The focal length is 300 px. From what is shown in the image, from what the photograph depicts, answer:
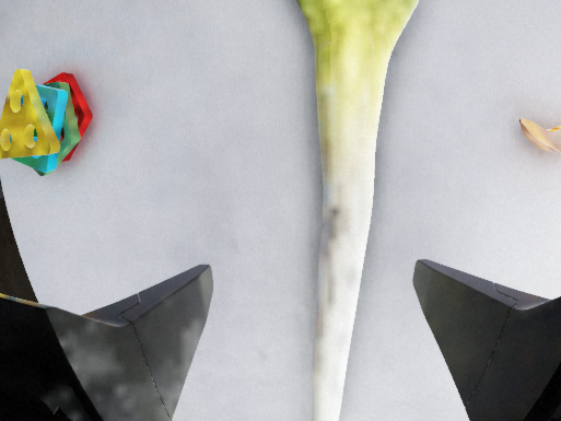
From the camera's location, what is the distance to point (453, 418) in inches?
7.88

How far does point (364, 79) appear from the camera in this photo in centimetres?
10.5

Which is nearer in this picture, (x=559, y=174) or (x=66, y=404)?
(x=66, y=404)

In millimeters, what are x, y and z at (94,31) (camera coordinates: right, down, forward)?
(-104, -100, 123)

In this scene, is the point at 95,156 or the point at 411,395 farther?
the point at 411,395

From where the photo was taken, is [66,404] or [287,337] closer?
[66,404]

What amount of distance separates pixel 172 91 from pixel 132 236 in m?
0.083

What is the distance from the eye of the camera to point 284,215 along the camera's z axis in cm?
14.9

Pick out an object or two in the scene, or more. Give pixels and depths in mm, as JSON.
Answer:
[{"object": "yellow triangle block", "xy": [31, 112], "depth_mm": 103}, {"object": "green pentagon block", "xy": [71, 141], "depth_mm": 125}]

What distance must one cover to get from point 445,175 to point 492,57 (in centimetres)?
7.6

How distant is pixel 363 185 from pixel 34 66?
0.677 feet

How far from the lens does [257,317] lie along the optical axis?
0.167 metres

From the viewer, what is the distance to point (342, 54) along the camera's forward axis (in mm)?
102

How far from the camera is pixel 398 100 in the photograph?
0.431 ft

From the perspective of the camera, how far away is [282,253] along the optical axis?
0.508 feet

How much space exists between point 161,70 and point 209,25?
1.29 inches

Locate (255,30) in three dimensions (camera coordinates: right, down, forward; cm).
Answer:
(-1.2, -8.6, 12.4)

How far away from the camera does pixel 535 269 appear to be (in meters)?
0.155
